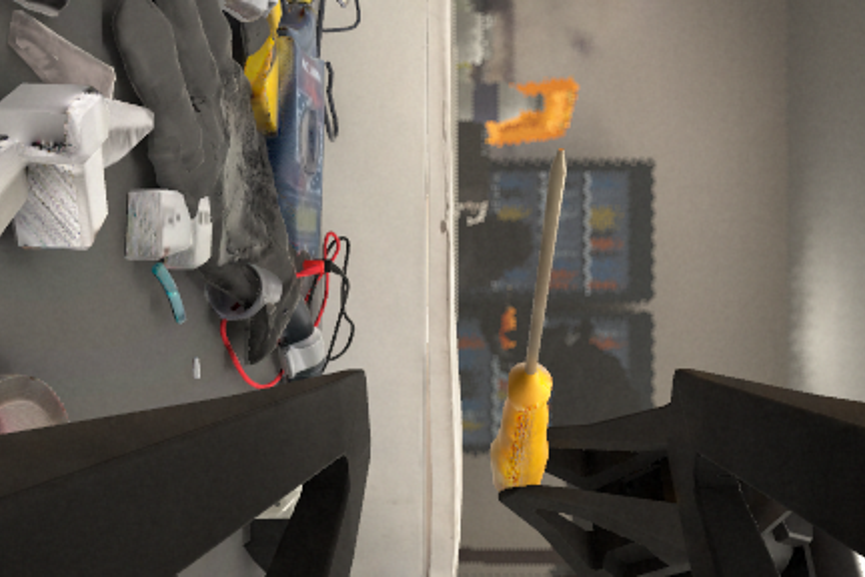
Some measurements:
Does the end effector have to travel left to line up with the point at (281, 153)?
Yep.
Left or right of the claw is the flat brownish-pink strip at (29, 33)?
It's left for the flat brownish-pink strip at (29, 33).
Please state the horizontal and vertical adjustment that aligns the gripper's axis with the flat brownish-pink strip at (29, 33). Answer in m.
The gripper should go 0.159 m left and 0.051 m up.
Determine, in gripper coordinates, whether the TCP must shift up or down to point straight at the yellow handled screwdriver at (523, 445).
Go down.
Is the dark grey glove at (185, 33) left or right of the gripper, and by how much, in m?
Close to 0.147 m left.
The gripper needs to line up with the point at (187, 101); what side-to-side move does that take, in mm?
Close to 144 mm left.
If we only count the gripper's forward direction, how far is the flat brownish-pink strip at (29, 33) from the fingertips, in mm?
Roughly 159 mm.
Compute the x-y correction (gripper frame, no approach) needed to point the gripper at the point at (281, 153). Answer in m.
Aligning the claw with the point at (281, 153) in the end effector's frame takes 0.142 m left and 0.022 m down.
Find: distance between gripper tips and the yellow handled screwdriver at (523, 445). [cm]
approx 15.6 cm
